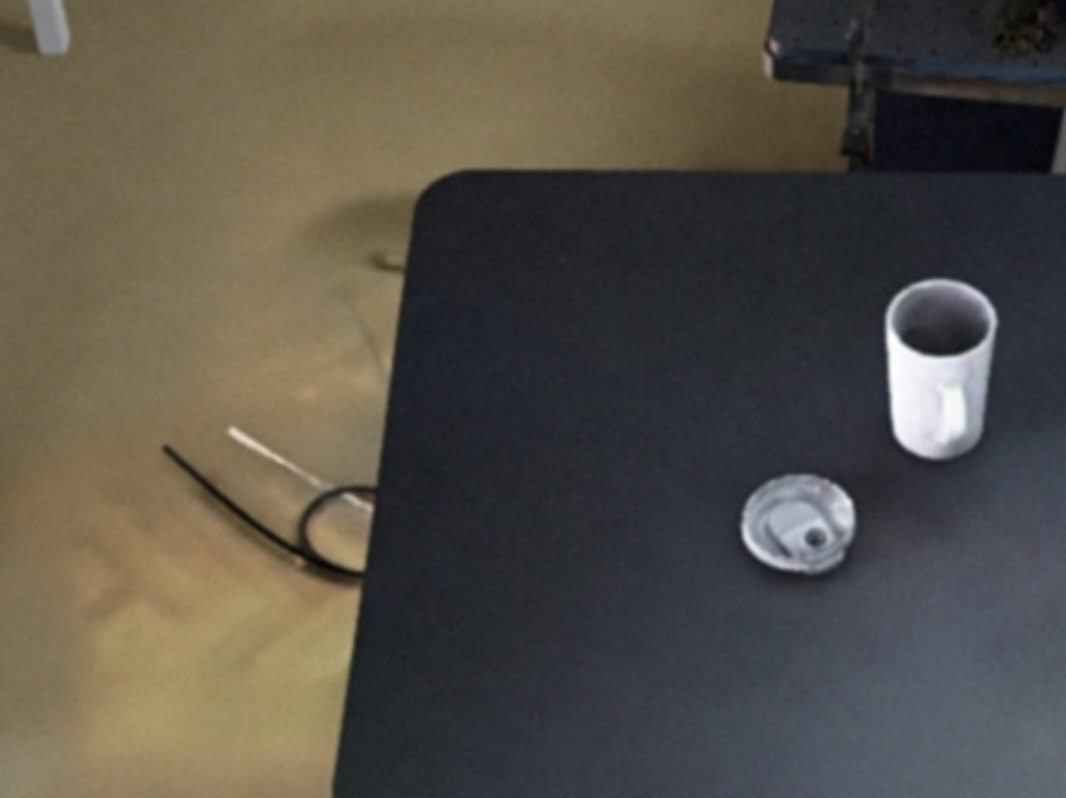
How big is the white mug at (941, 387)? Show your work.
Physical size ≈ 14.6 cm
Opposite edges: (941, 279), (941, 458)
Apparent size = 458 - 279 = 179 px
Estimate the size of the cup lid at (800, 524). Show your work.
Physical size ≈ 8.5 cm
Opposite edges: (743, 524), (852, 524)
Apparent size = 852 - 743 = 109 px
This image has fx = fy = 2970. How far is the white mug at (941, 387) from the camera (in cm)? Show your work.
Distance = focal length · physical size / apparent size = 2970 · 14.6 / 179 = 242.2 cm
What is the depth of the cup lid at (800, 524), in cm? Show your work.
Distance = focal length · physical size / apparent size = 2970 · 8.5 / 109 = 231.6 cm
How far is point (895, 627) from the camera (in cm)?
225.2
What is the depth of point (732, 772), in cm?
215.4
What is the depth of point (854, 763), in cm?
216.3
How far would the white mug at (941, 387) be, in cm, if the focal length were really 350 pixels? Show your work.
Distance = focal length · physical size / apparent size = 350 · 14.6 / 179 = 28.5 cm
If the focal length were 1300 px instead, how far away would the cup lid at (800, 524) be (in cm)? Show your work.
Distance = focal length · physical size / apparent size = 1300 · 8.5 / 109 = 101.4 cm
